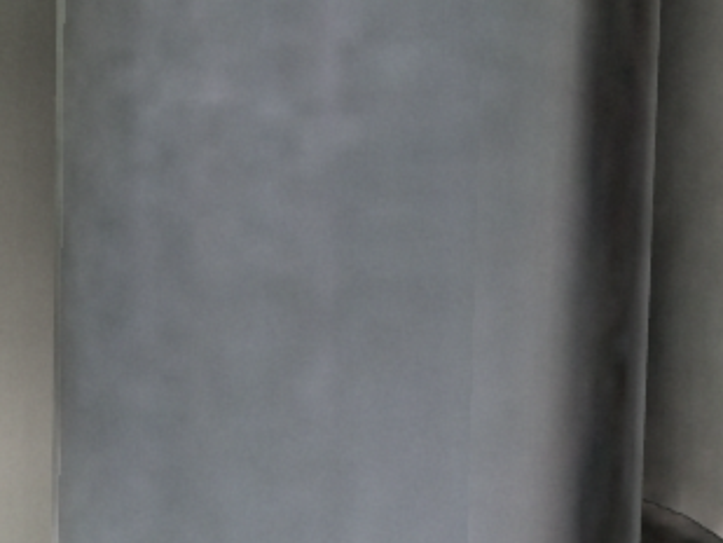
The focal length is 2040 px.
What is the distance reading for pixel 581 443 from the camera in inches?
3.31

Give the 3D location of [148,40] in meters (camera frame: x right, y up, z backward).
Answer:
(-0.009, 0.009, -0.082)

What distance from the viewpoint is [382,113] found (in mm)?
79

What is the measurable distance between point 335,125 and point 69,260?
0.049 ft

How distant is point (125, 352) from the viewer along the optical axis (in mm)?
83

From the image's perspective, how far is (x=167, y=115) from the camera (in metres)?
0.082

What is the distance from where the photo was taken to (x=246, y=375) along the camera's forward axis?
80mm

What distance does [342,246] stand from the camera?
0.079 meters

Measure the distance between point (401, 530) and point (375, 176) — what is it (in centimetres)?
1.4

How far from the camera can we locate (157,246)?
0.269ft

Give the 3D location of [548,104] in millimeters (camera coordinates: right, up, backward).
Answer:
(7, 7, -82)

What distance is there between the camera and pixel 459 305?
3.16 inches

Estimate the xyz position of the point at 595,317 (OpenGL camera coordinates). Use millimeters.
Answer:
(10, -2, -84)

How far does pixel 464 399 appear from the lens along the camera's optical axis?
0.264 feet
